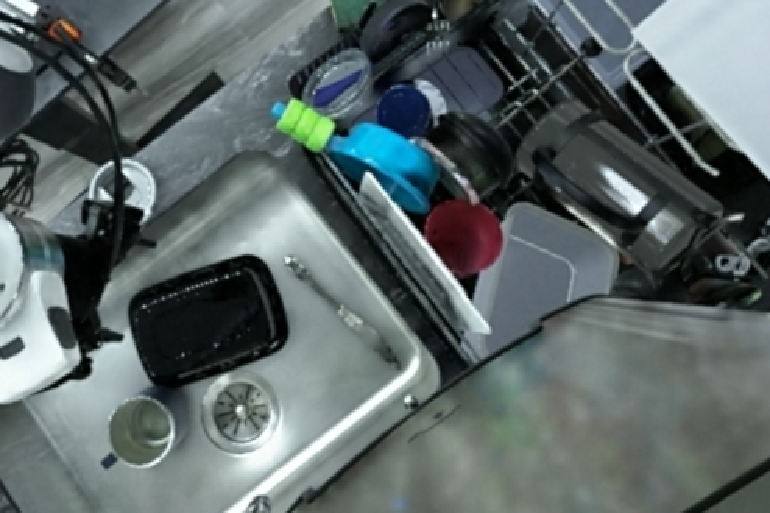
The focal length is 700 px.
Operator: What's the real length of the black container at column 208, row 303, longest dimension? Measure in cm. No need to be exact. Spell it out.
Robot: Twenty-three centimetres.
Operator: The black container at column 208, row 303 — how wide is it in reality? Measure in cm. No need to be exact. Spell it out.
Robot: Fifteen centimetres.
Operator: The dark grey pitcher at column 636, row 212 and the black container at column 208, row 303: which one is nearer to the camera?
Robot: The dark grey pitcher.
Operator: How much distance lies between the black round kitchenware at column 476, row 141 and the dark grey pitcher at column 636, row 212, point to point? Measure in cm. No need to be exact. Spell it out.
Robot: Sixteen centimetres.
